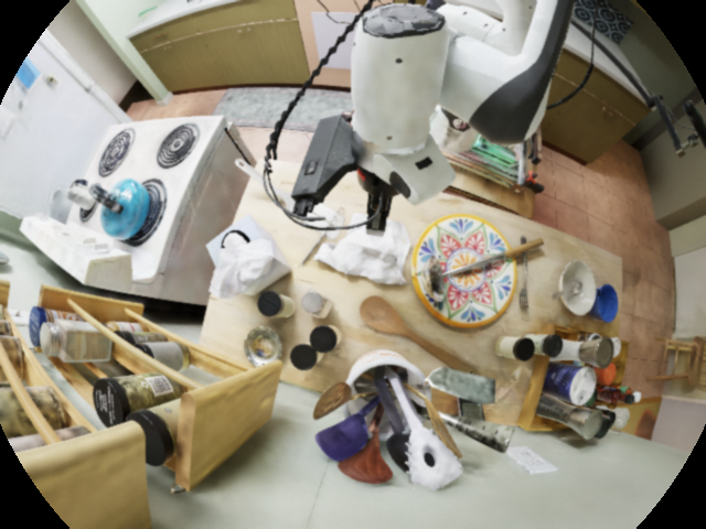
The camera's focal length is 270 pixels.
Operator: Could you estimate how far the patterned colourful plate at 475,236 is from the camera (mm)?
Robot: around 590 millimeters
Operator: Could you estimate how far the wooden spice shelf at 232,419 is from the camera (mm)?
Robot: around 217 millimeters
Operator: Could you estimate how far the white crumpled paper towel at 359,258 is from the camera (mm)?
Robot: around 575 millimeters
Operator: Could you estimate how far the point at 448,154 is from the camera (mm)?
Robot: around 667 millimeters
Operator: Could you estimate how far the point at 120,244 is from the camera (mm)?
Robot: around 643 millimeters
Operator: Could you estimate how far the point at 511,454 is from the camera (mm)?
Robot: around 332 millimeters
